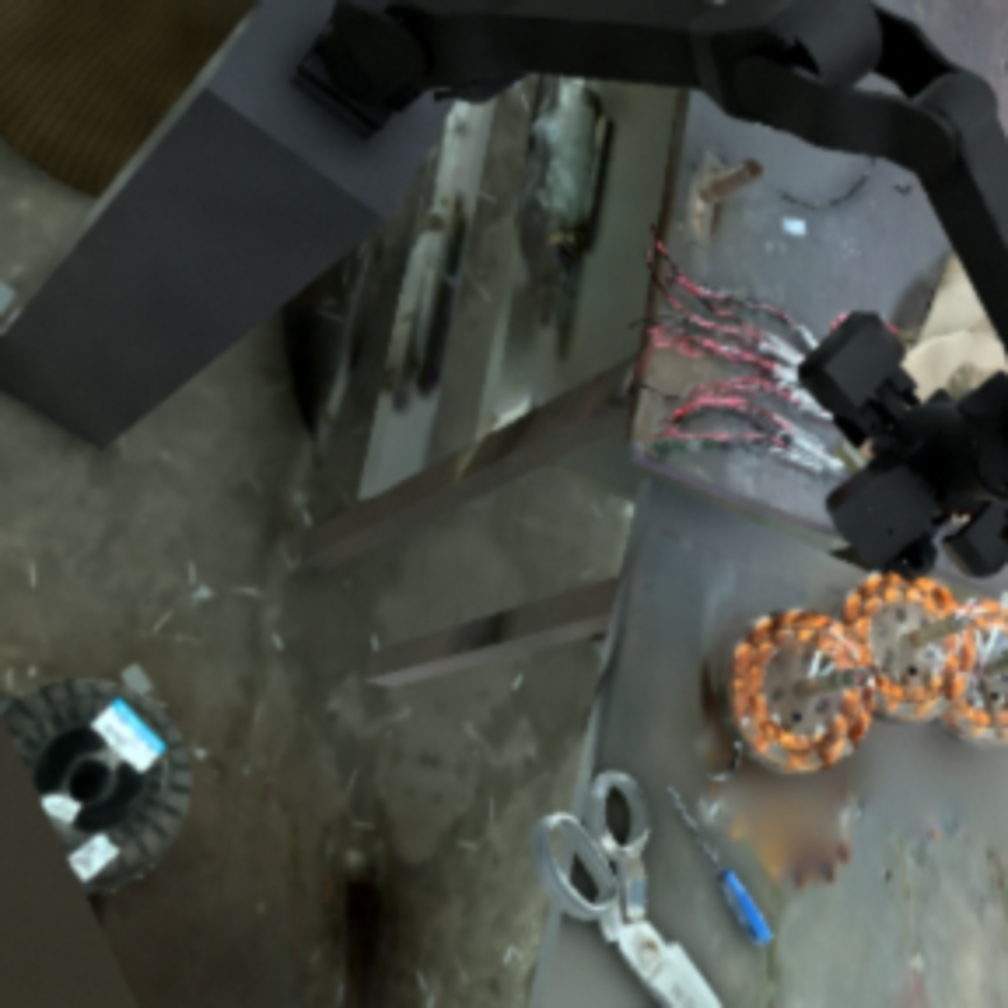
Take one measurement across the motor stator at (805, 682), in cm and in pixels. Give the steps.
Actual size ≈ 12.3 cm
Edge pixels: (796, 773), (813, 609)
Size in the image = √((813 - 796)² + (773 - 609)²) = 165 px
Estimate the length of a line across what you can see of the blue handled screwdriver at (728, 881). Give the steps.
Actual size ≈ 13.2 cm
Edge pixels: (674, 791), (766, 944)
Size in the image = √((766 - 674)² + (944 - 791)²) = 179 px
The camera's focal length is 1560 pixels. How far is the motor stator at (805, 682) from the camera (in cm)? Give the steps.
Distance = focal length · actual size / size in the image = 1560 · 12.3 / 165 = 116.3 cm
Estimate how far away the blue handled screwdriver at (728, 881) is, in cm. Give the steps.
Distance = focal length · actual size / size in the image = 1560 · 13.2 / 179 = 115.0 cm
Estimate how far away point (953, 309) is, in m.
1.314
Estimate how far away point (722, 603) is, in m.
1.189
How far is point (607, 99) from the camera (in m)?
1.526
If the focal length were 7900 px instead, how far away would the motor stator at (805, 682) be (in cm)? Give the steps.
Distance = focal length · actual size / size in the image = 7900 · 12.3 / 165 = 588.9 cm
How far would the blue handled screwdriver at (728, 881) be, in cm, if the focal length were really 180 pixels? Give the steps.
Distance = focal length · actual size / size in the image = 180 · 13.2 / 179 = 13.3 cm
